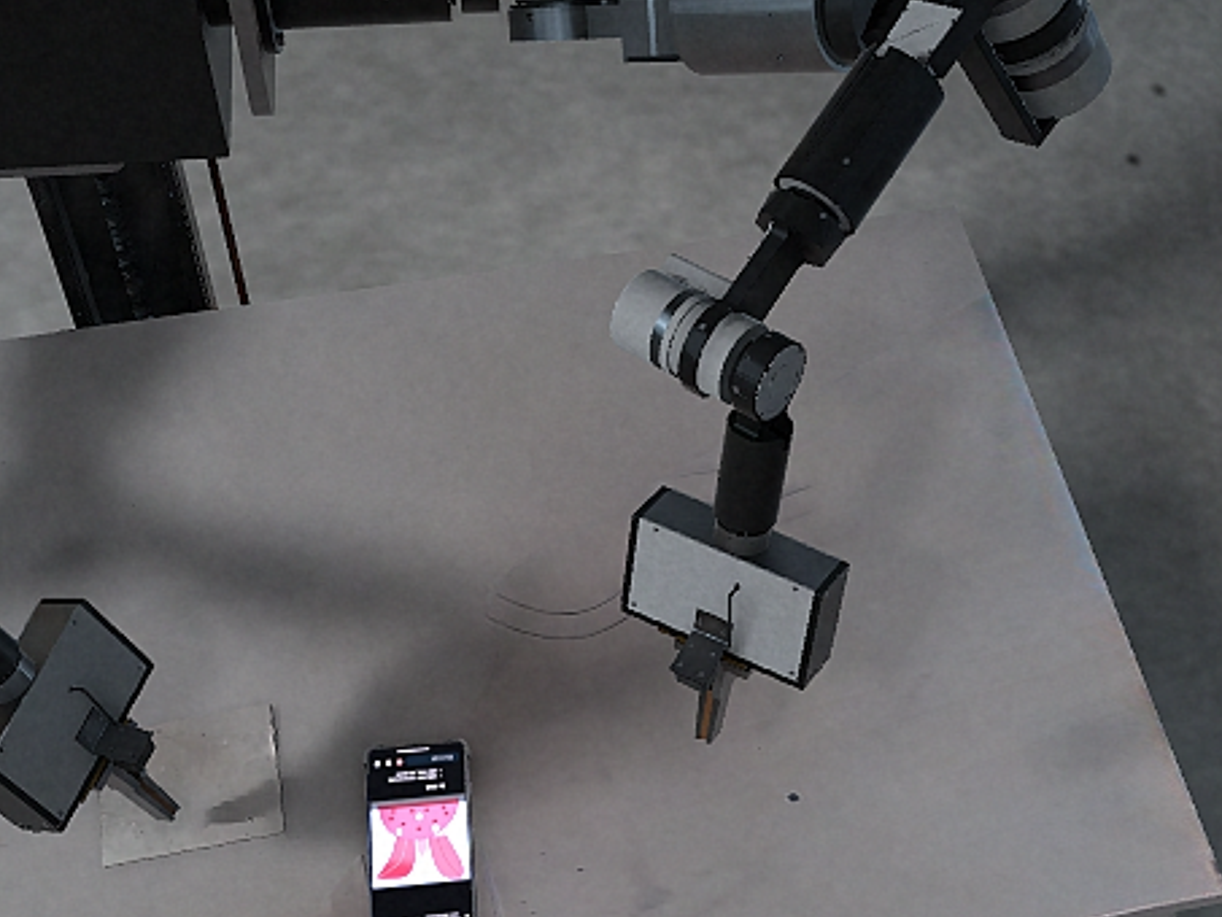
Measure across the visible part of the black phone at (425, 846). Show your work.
Real size ≈ 7.7 cm
Edge pixels: (367, 850), (471, 843)
Apparent size = √((471 - 367)² + (850 - 843)²) = 104 px
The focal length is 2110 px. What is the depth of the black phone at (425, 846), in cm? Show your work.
Distance = focal length × real size / apparent size = 2110 × 7.7 / 104 = 156.2 cm
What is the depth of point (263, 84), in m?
1.600
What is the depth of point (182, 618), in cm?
169.6
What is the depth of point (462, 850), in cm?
157.8
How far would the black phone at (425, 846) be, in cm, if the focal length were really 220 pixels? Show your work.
Distance = focal length × real size / apparent size = 220 × 7.7 / 104 = 16.3 cm
